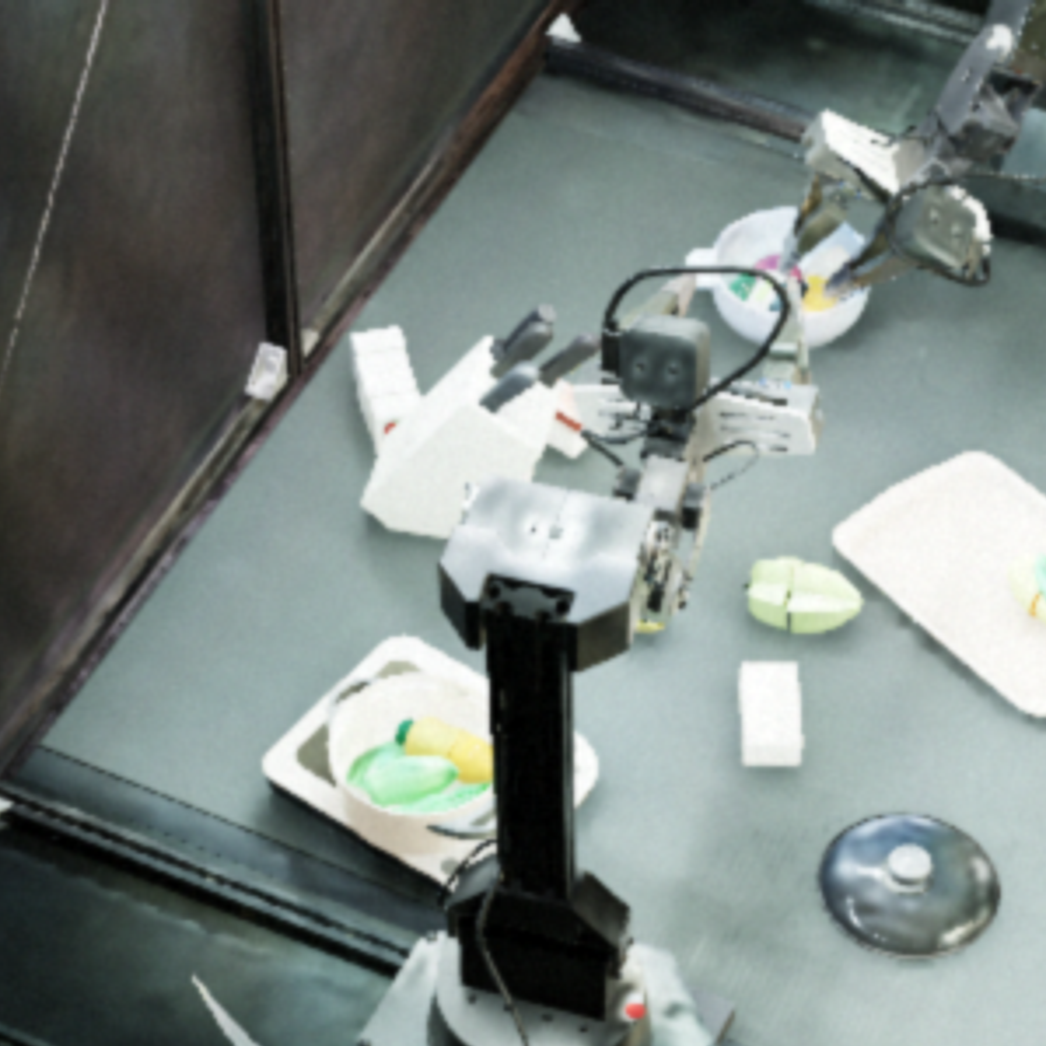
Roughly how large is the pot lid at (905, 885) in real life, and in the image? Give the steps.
Real size ≈ 11.7 cm
Opposite edges: (815, 885), (999, 885)
Size in pixels = 999 - 815 = 184 px
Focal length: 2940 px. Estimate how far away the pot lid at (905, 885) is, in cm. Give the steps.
Distance = focal length · real size / size in pixels = 2940 · 11.7 / 184 = 186.9 cm
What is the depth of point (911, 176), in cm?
205.4
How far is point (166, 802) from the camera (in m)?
1.956
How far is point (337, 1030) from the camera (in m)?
1.840
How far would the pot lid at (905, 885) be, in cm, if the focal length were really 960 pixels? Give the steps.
Distance = focal length · real size / size in pixels = 960 · 11.7 / 184 = 61.0 cm
